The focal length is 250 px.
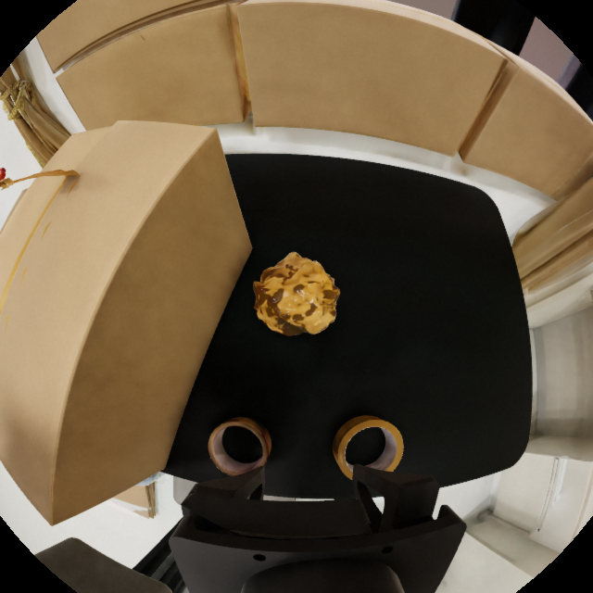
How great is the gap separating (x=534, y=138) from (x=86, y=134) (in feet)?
2.530

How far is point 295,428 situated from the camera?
0.343 meters

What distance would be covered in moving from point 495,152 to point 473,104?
13.1 cm

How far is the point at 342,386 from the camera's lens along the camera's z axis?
0.363 meters

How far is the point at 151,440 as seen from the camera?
10.11 inches

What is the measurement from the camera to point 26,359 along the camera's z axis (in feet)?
0.400

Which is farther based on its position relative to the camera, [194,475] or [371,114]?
[371,114]

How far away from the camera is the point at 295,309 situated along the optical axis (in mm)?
332

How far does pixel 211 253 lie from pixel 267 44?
328 mm

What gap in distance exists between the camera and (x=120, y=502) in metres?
0.735

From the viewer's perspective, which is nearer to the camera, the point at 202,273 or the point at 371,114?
the point at 202,273

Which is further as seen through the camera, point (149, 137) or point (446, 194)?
point (446, 194)

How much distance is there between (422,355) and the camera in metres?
0.377

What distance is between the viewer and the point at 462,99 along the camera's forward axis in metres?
0.270

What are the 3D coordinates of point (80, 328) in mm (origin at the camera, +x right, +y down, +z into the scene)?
(-155, 23, 135)

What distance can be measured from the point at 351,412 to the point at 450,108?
0.536m

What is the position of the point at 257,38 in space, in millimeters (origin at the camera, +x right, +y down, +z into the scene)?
(-57, -375, 229)
